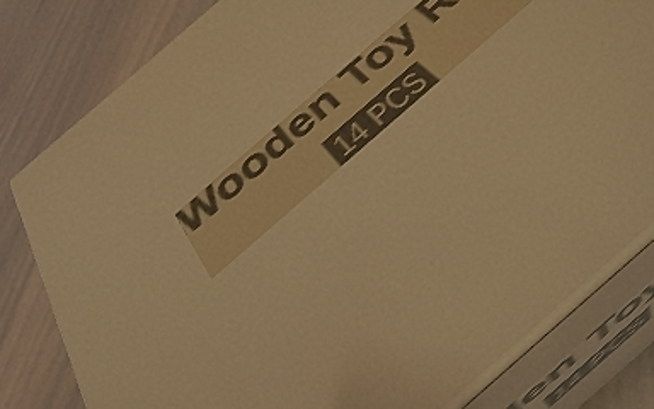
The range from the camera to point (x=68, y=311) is 0.19 meters.
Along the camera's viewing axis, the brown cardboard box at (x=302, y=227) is 0.17 meters out.
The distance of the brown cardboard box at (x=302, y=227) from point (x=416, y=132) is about 0.04 meters.
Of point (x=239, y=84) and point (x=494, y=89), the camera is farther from point (x=239, y=84).
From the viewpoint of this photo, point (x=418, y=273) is 0.15 meters away.
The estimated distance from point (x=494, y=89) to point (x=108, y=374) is 0.12 meters.
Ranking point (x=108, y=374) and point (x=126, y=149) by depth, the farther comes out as point (x=126, y=149).
